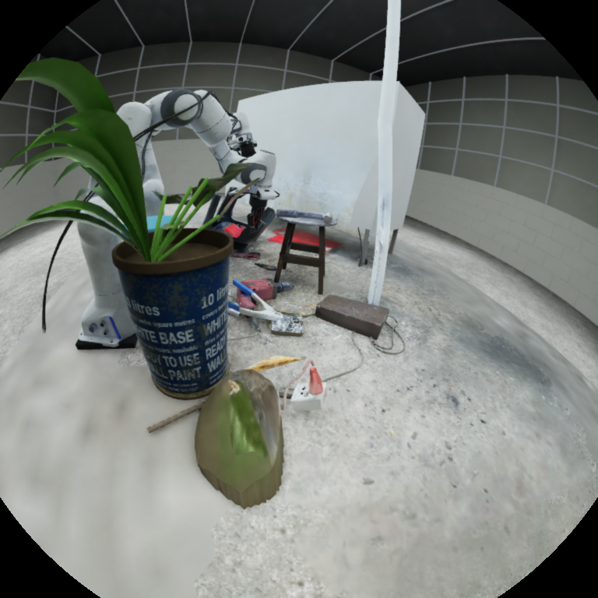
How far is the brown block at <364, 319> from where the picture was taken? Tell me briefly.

The depth at the brown block at <364, 319> is 74 cm.

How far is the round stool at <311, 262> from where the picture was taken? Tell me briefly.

The depth at the round stool at <311, 262> is 93 cm.

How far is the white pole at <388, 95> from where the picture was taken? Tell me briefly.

The depth at the white pole at <388, 95> is 59 cm.

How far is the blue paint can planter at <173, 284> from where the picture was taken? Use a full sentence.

The depth at the blue paint can planter at <173, 284> is 34 cm.

